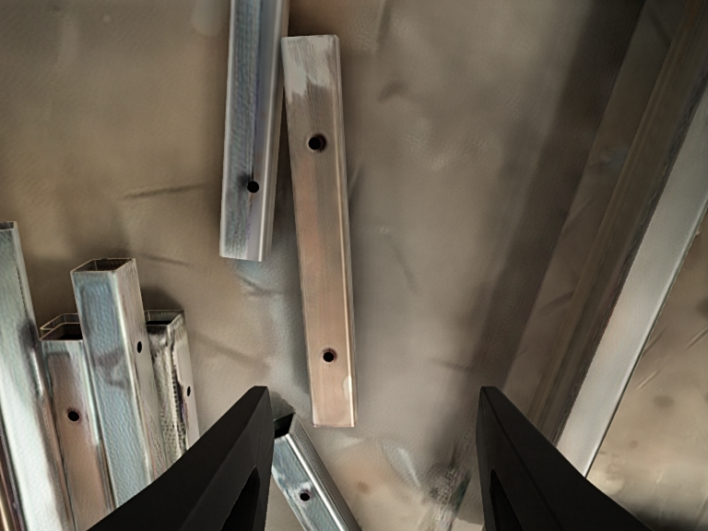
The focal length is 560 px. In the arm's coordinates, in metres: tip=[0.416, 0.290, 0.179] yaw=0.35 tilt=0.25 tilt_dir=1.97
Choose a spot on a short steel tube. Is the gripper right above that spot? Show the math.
Short steel tube: pixel (329, 295)
Spot straight below the gripper: (380, 269)
Offset right in the picture: about -0.017 m
Offset up in the picture: about -0.003 m
Picture right, in the arm's axes = (cos(yaw), sin(yaw)) = (cos(0.35), sin(0.35)) = (0.939, 0.343)
Picture up, in the arm's axes = (-sin(yaw), cos(yaw)) = (-0.343, 0.939)
Move = offset right * picture right + offset up * picture up = -0.017 * (0.939, 0.343) + (-0.003) * (-0.343, 0.939) = (-0.015, -0.009) m
Goal = tip + move = (0.416, 0.290) + (-0.015, -0.009) = (0.401, 0.281) m
Distance to move = sqrt((-0.015)^2 + (-0.009)^2) = 0.017 m
Lined up (within 0.02 m)? 0.017 < 0.02, so yes
